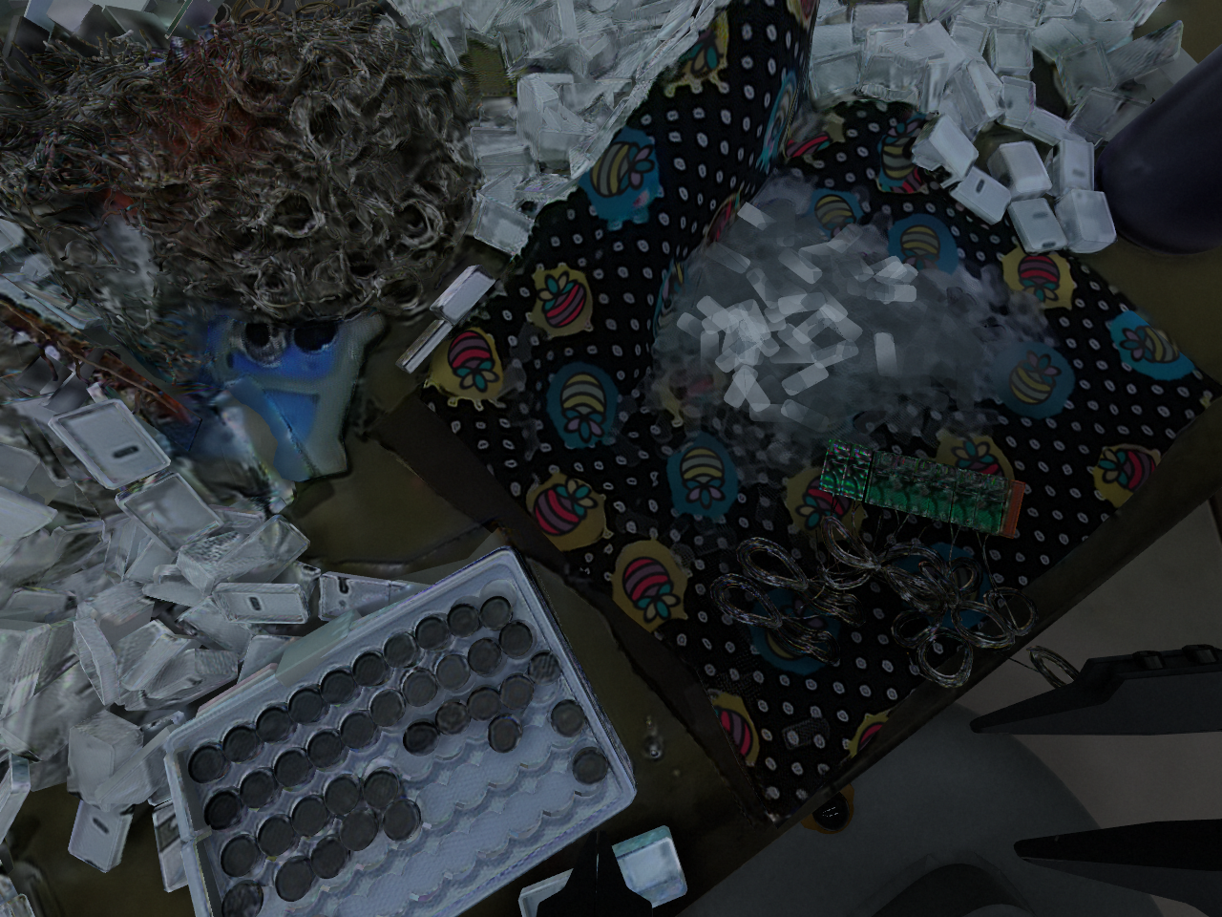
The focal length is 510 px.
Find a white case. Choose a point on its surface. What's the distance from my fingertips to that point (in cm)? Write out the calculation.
Where the fingertips would meet: at (598, 832), depth ≈ 15.0 cm
White case: at (1024, 212), depth ≈ 23.5 cm
Forward = object depth - fingertip depth = 23.5 - 15.0 = 8.5 cm
Right of the fingertips ≈ 19.6 cm
Down from the fingertips ≈ -22.5 cm
Straight-line distance = √(forward² + right² + down²) = √(8.5² + 19.6² + (-22.5)²) = 31.0 cm
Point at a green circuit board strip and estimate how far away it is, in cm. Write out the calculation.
Pixel: (918, 493)
Opposite edges: (949, 465), (949, 687)
Apparent size = 687 - 465 = 222 px
Actual size ≈ 8.2 cm
Depth = focal length · actual size / apparent size = 510 · 8.2 / 222 = 18.8 cm
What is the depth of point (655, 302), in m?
0.208
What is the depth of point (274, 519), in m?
0.191
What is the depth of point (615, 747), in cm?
16.9
